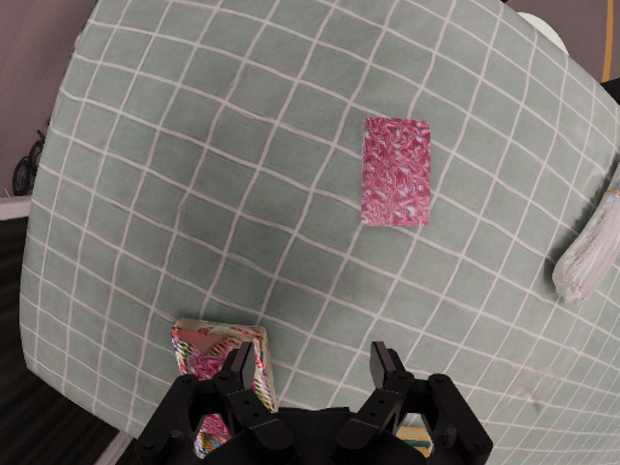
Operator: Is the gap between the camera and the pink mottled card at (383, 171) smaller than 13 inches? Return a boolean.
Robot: True
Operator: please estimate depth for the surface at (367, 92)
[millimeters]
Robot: Roughly 233 millimeters
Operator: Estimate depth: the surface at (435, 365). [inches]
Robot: Roughly 10.7 inches
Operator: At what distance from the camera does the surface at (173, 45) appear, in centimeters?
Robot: Roughly 22.3 centimeters
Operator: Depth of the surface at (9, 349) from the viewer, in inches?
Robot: Roughly 10.7 inches
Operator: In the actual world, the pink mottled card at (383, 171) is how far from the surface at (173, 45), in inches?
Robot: Roughly 8.1 inches
